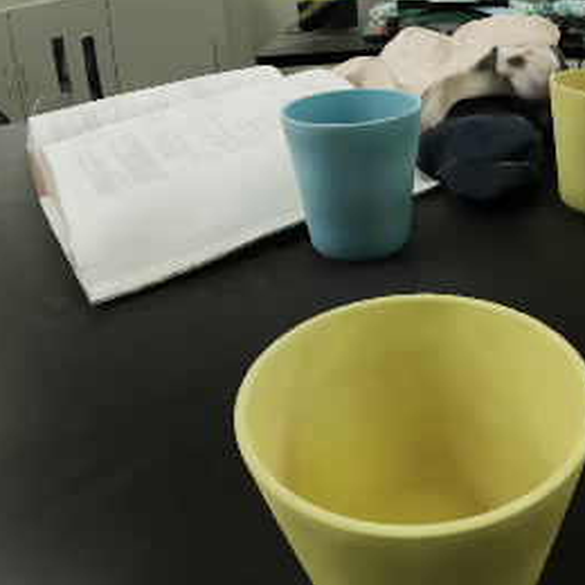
please estimate depth for the yellow cup at column 424, row 410
Tell me briefly.
Answer: Measured from the camera, the yellow cup at column 424, row 410 is 17.8 centimeters away.
How far off is the stop button at column 331, row 14 from whoever took this picture? Tell me briefly.
Answer: The depth of the stop button at column 331, row 14 is 92.4 centimeters.
How far back from the lens is pixel column 232, row 457? Tell me briefly.
Answer: Pixel column 232, row 457 has a depth from the camera of 24.2 centimeters.
